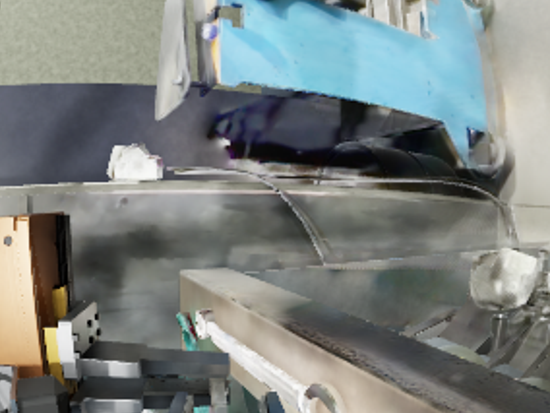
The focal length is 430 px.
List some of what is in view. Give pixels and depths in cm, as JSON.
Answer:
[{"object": "silver spanner", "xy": [312, 392], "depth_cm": 23.9}, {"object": "blue trolley", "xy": [427, 88], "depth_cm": 99.1}]

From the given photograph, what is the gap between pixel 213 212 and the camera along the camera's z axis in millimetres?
721

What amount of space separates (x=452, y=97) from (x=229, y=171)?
0.64 meters

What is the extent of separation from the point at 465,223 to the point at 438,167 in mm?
314

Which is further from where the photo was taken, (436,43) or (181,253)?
(436,43)

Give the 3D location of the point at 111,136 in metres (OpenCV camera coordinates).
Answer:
(-0.480, -0.221, 1.222)

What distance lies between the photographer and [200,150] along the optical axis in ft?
4.46

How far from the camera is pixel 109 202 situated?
0.64m

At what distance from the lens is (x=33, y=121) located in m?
1.11

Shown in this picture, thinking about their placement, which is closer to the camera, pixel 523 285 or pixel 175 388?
pixel 175 388

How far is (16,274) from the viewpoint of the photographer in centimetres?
15.2

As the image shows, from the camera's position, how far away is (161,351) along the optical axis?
184 mm

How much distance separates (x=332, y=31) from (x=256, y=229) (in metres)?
0.45

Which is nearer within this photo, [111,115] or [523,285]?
[523,285]

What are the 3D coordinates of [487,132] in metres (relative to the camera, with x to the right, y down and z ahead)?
(0.595, -0.226, 1.119)

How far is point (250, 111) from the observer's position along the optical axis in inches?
56.74

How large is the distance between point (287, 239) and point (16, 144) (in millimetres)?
852

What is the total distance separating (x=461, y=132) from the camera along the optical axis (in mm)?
1052
